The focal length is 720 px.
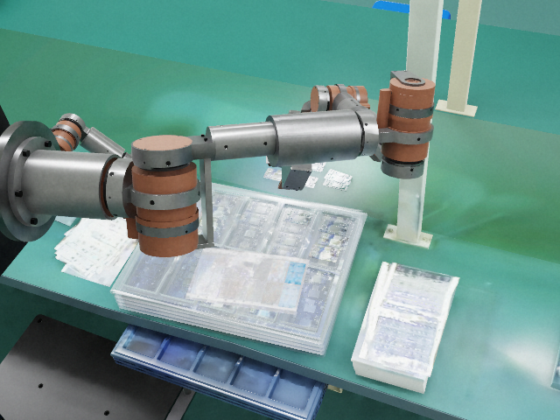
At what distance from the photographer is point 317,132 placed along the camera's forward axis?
39.30 inches

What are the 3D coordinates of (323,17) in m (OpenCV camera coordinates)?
(0.131, -0.583, 2.188)

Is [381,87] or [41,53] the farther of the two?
[41,53]

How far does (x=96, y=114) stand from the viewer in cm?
197.7

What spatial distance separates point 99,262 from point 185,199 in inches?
28.84

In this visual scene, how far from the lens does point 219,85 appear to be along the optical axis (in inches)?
79.37

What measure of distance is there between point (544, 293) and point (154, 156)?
3.024ft

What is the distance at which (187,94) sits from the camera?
6.568 feet

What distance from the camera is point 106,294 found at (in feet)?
5.144

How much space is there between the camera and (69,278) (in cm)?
160.5

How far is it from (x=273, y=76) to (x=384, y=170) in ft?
3.276

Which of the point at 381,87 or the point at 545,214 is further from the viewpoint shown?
the point at 381,87

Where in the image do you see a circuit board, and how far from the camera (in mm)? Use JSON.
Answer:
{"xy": [296, 214], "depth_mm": 1580}

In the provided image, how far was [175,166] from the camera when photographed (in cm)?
95.7

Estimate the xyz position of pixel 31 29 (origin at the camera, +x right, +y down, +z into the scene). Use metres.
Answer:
(-0.791, -0.576, 2.284)

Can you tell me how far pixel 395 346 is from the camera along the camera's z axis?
53.57 inches

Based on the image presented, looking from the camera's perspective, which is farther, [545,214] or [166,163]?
[545,214]

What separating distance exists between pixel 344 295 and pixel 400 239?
0.191m
